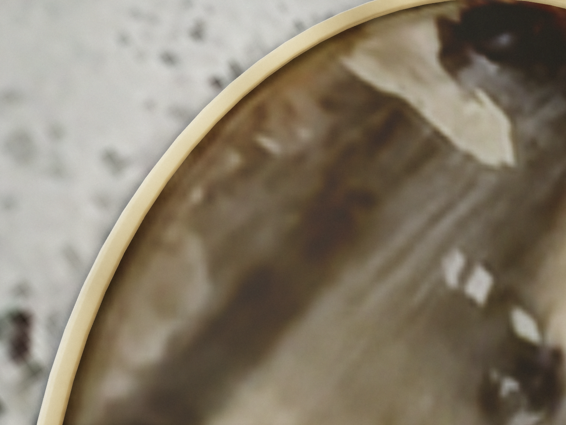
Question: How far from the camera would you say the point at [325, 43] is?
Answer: It's roughly 0.175 m from the lens.

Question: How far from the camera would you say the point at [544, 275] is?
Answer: It's roughly 0.189 m from the lens.

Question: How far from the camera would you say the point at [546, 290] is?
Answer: It's roughly 0.188 m from the lens.

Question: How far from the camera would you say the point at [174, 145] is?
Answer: It's roughly 0.152 m from the lens.

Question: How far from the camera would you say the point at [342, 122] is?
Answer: It's roughly 0.172 m from the lens.

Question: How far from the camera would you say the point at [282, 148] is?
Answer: It's roughly 0.164 m from the lens.

